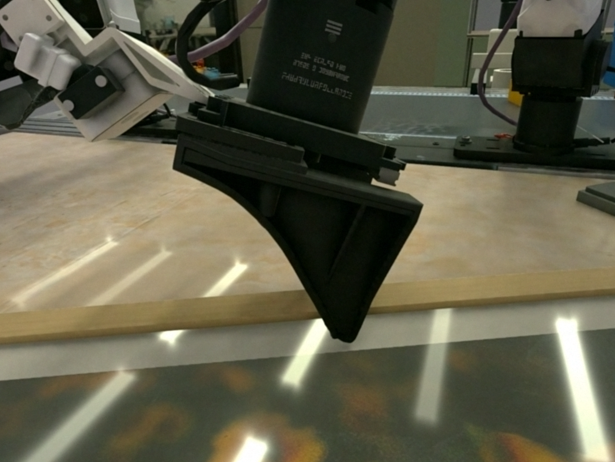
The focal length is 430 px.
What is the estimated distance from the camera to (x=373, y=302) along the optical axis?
9.54 inches

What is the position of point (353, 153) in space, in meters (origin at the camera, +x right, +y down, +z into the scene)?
(0.019, -0.033, 0.182)

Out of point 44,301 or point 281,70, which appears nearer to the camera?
point 281,70

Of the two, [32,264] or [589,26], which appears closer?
[32,264]

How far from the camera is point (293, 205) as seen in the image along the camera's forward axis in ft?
0.631

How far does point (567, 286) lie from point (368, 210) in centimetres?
14.2

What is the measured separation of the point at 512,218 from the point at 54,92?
0.473 metres

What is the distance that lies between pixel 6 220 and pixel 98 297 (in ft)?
0.658

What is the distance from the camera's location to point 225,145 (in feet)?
0.537

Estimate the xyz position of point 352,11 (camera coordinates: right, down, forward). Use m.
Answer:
(0.018, -0.088, 0.174)

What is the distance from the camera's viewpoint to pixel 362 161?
18.3 centimetres

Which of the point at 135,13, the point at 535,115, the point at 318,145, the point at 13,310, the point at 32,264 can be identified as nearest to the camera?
the point at 318,145

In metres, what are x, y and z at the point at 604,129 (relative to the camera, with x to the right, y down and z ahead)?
(0.440, -0.149, 0.639)

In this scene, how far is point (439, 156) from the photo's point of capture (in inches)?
21.49

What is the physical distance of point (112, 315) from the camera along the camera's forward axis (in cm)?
23.8

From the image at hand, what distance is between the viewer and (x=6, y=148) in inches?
26.19

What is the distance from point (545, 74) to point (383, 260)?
0.382 meters

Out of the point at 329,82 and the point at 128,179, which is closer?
the point at 329,82

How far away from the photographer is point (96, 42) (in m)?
0.177

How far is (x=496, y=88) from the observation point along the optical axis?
3.306 feet

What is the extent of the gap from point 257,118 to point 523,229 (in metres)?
0.279

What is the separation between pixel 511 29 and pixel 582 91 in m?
0.838

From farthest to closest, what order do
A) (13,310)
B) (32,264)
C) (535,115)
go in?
(535,115), (32,264), (13,310)
